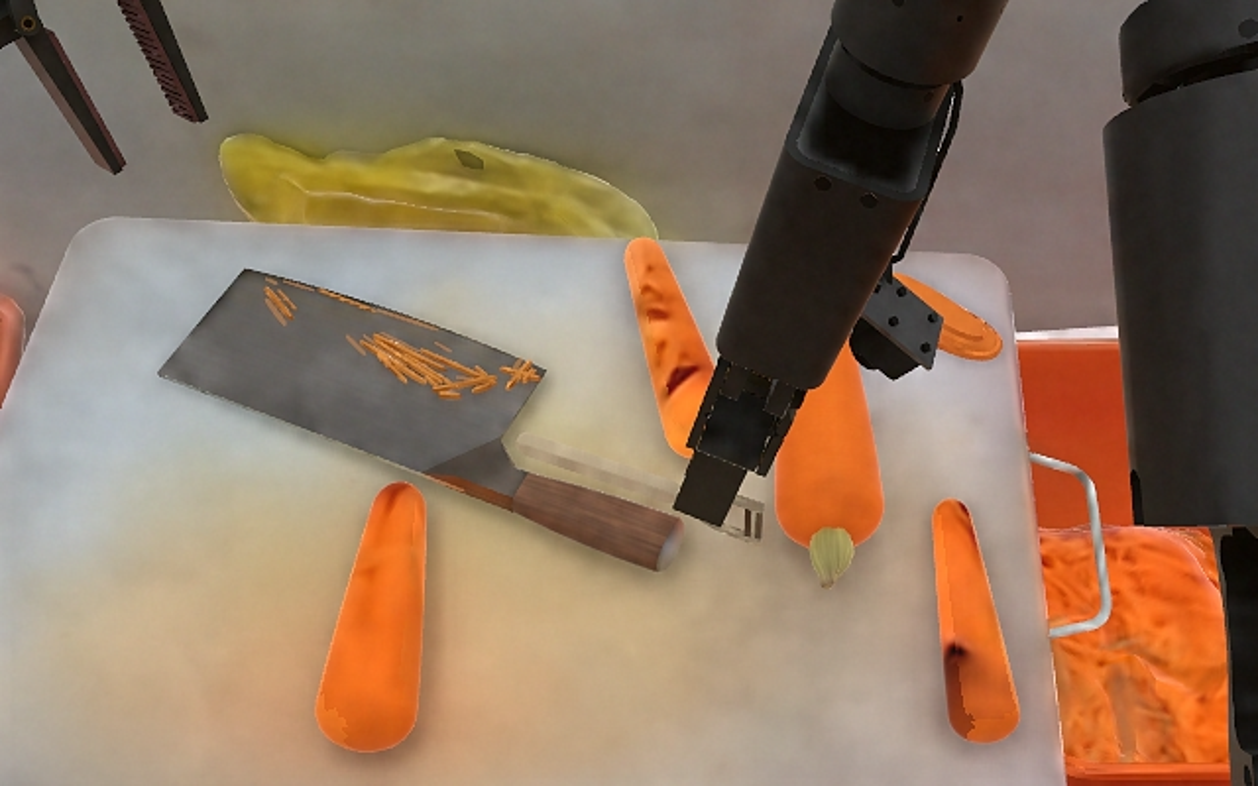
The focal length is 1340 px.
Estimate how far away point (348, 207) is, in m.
0.894
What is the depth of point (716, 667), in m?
0.644
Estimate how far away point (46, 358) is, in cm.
75.9
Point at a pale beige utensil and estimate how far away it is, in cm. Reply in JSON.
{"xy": [606, 466], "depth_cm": 61.6}
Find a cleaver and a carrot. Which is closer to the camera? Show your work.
Cleaver: at (266, 336), depth ≈ 76.0 cm
Carrot: at (979, 710), depth ≈ 59.9 cm
Depths: 59.9 < 76.0
Closer: carrot
